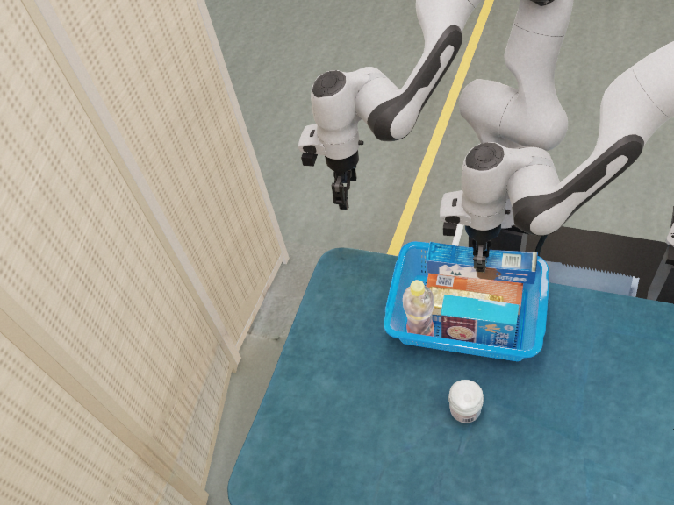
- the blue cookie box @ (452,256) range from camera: 1.5 meters
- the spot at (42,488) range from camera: 1.4 meters
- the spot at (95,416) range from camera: 1.5 meters
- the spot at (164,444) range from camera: 1.9 meters
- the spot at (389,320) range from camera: 1.5 meters
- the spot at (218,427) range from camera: 2.3 meters
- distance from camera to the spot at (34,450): 1.3 meters
